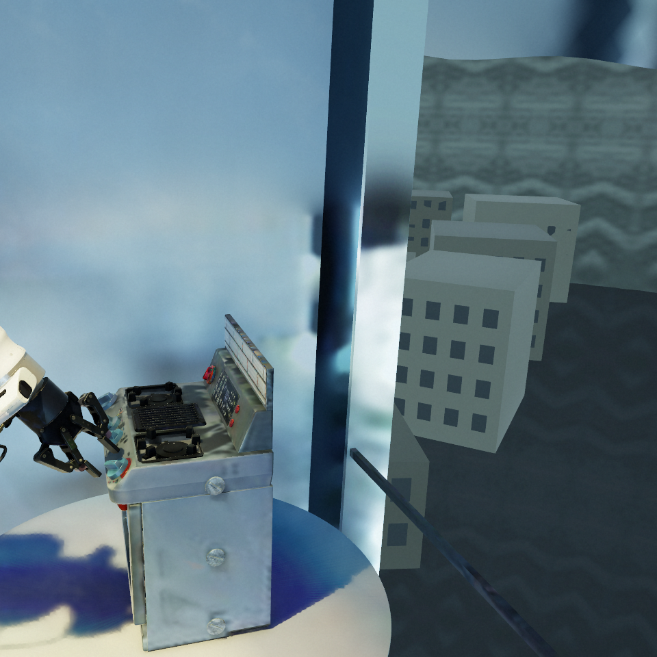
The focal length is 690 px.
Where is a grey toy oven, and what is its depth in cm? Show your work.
Position in the image: (187, 564)
Opposite edges: (107, 490), (272, 475)
Size in the image = √((272 − 107)² + (490 − 475)²) = 166 px
True size ≈ 27.7 cm
Distance from the camera = focal length × true size ÷ size in the image = 690 × 27.7 ÷ 166 = 115.1 cm
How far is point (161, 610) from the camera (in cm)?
121.1
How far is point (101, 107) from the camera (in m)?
1.769
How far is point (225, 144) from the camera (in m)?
1.905
